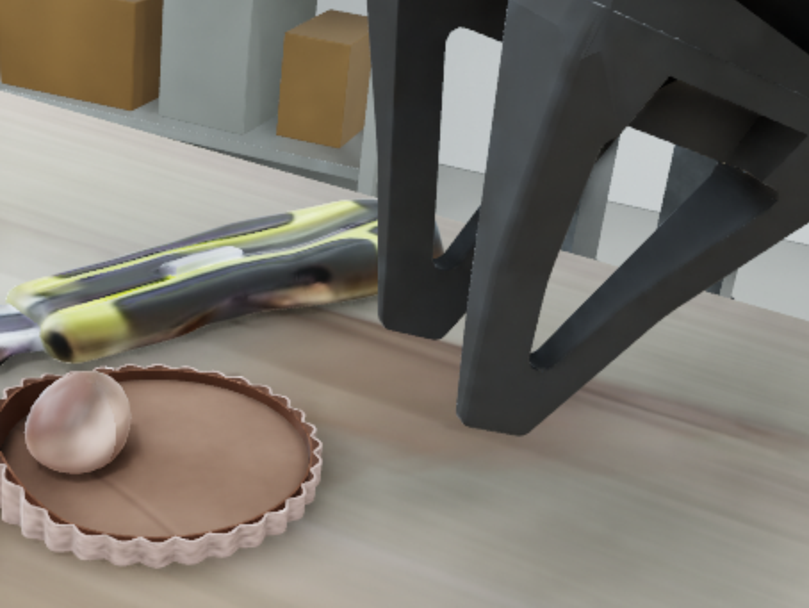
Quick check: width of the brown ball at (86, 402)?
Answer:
1.0 inches
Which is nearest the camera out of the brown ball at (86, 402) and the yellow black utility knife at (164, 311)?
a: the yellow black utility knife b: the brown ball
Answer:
b
